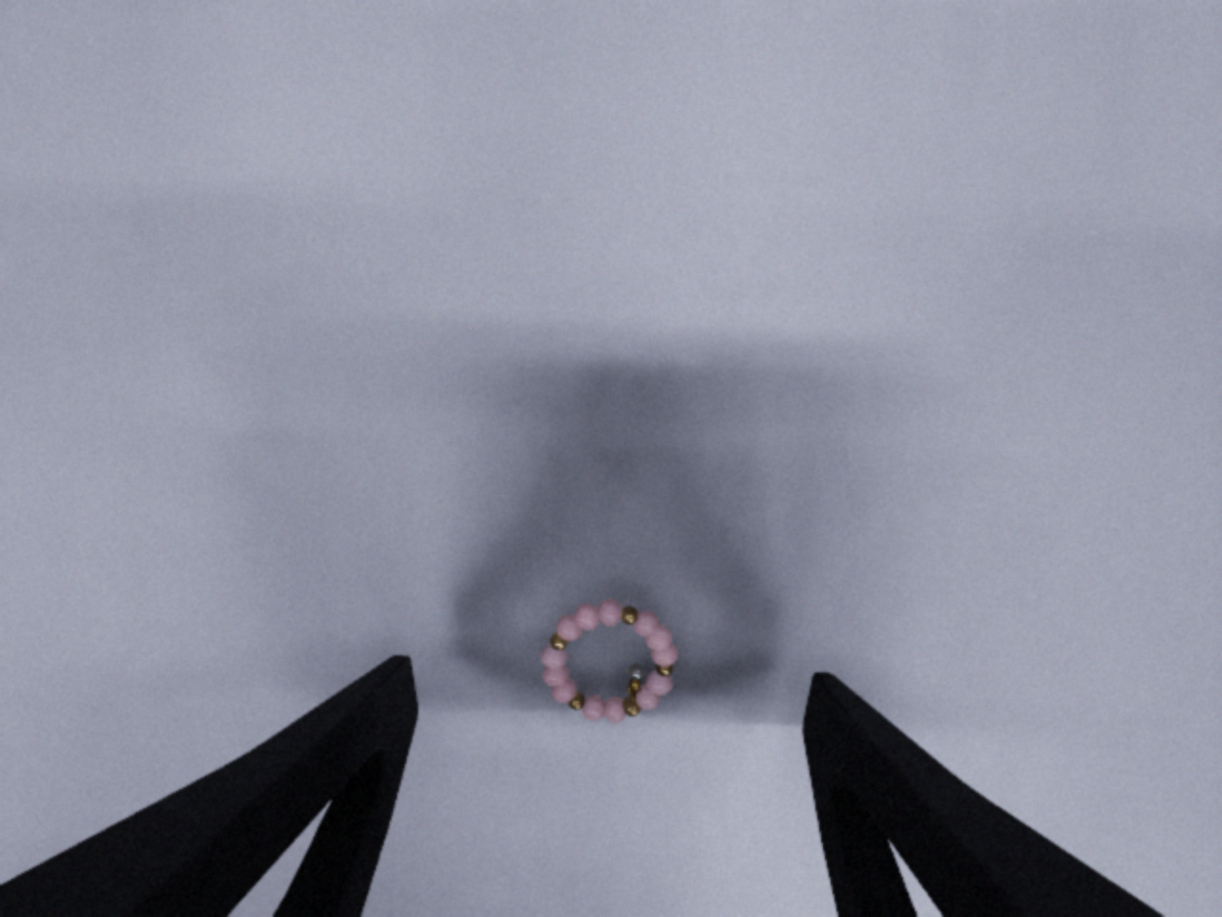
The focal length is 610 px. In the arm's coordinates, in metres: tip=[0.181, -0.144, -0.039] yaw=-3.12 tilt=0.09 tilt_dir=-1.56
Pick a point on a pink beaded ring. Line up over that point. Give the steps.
Pink beaded ring: at (611, 709)
Going straight down, the gripper lands at: (611, 647)
Offset right in the picture ≈ 0.001 m
Offset up in the picture ≈ -0.011 m
Picture right, in the arm's axes = (cos(yaw), sin(yaw)) = (cos(-3.12), sin(-3.12)) = (-1.000, -0.022)
Picture up, in the arm's axes = (-sin(yaw), cos(yaw)) = (0.022, -1.000)
Move = offset right * picture right + offset up * picture up = 0.001 * (-1.000, -0.022) + (-0.011) * (0.022, -1.000) = (-0.001, 0.011) m
Goal = tip + move = (0.181, -0.144) + (-0.001, 0.011) = (0.180, -0.133) m
Distance to move = sqrt((-0.001)^2 + 0.011^2) = 0.011 m
Already lined up (within 0.02 m)? 0.011 < 0.02, so yes
